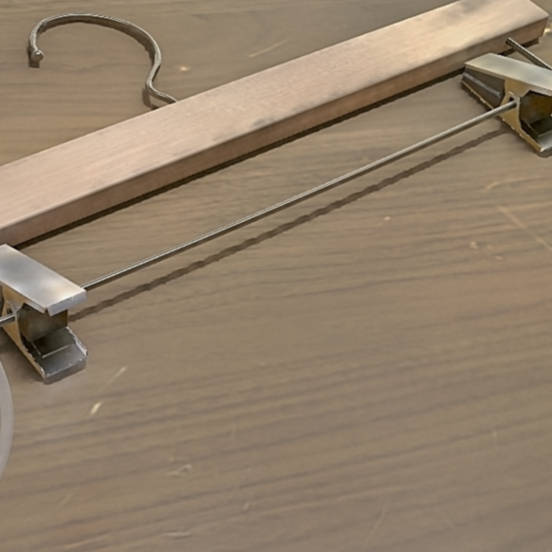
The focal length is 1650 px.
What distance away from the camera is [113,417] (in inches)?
20.83

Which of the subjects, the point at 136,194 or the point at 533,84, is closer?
the point at 136,194

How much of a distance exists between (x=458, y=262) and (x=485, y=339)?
38 mm

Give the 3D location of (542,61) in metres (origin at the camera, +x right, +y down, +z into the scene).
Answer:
(0.111, -0.090, 0.687)

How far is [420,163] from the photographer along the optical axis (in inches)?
25.40

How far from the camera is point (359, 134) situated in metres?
0.65

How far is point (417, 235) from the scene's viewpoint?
61.6 centimetres

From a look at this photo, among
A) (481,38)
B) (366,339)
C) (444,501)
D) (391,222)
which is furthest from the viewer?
(481,38)

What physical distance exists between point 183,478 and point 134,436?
0.02 meters

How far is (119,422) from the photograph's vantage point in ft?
1.73

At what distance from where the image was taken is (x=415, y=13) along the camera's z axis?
2.340 ft

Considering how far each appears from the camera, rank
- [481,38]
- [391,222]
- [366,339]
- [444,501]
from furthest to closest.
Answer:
[481,38]
[391,222]
[366,339]
[444,501]

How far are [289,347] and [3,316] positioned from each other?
0.10 metres

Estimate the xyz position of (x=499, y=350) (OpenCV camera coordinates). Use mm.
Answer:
(79, 26, 584)

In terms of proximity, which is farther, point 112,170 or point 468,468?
point 112,170

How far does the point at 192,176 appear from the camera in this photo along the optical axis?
0.61m

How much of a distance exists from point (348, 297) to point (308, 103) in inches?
3.49

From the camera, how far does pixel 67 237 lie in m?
0.58

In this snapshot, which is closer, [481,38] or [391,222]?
[391,222]

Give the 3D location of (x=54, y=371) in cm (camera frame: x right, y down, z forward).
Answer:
(-7.2, 3.1, 53.4)

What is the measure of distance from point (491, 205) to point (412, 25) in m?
0.10

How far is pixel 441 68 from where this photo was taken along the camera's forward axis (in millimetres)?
677

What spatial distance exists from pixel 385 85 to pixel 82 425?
21.0 cm
